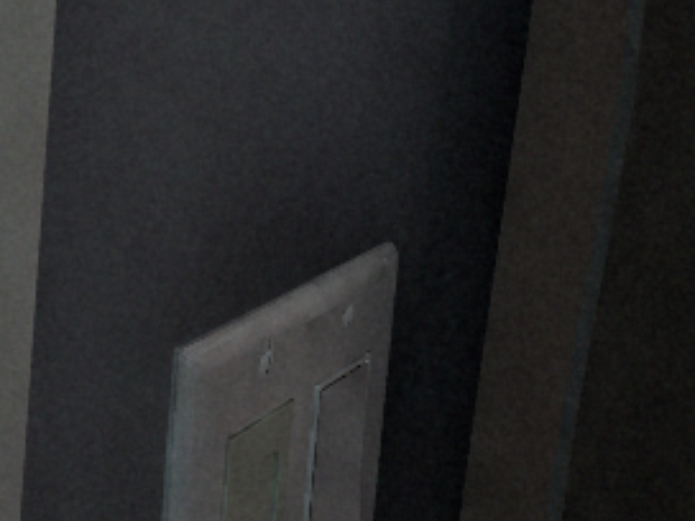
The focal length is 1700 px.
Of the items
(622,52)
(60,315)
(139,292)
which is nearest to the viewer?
(60,315)

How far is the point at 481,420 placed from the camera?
55.6cm

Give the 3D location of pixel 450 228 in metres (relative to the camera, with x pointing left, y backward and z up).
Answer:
(-0.033, -0.541, 0.010)

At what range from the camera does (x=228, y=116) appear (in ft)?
1.30

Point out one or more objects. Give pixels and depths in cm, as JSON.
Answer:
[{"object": "light switch", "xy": [346, 407], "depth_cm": 47.8}]

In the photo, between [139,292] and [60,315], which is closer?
[60,315]

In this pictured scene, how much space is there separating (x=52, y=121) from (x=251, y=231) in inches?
3.75

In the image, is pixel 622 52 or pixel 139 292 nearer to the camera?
pixel 139 292

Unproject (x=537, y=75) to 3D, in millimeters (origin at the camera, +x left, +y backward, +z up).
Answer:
(-58, -520, 57)

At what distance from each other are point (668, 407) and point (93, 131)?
319 millimetres

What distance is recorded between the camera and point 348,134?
0.46 meters

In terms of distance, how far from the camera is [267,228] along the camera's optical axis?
1.399ft

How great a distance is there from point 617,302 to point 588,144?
0.14m

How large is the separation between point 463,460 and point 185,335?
21.8 centimetres

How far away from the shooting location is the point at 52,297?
34.7cm

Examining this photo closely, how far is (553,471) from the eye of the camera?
499mm

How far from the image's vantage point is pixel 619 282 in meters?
0.61

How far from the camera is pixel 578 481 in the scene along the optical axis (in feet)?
2.07
